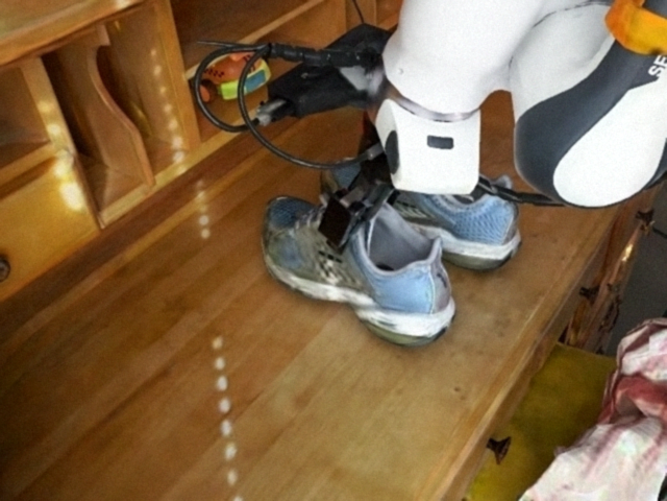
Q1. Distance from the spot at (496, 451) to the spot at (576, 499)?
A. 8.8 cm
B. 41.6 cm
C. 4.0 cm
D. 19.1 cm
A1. D. 19.1 cm

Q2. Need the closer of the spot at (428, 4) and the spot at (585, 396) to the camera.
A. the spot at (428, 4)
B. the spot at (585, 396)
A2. A. the spot at (428, 4)

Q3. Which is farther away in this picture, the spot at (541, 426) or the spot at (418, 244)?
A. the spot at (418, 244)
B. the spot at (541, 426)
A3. B. the spot at (541, 426)

